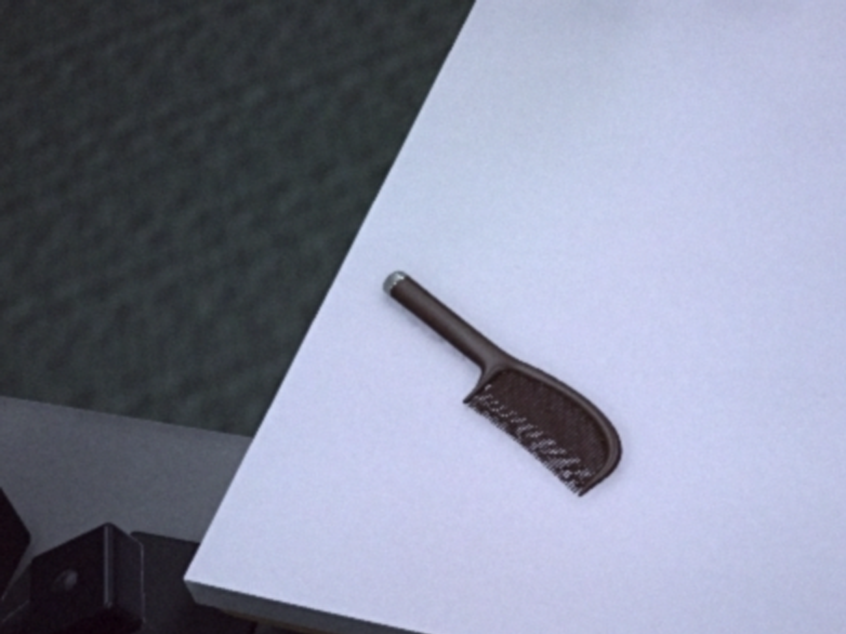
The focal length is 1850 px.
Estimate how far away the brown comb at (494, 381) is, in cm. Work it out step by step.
Real size: about 4.3 cm
Endpoints: (472, 408), (514, 357)
Size in pixels = sqrt((514 - 472)^2 + (408 - 357)^2) = 66 px
Depth = focal length * real size / size in pixels = 1850 * 4.3 / 66 = 120.5 cm
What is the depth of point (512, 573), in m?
1.067
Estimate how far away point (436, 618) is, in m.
1.056
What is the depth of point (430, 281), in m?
1.218
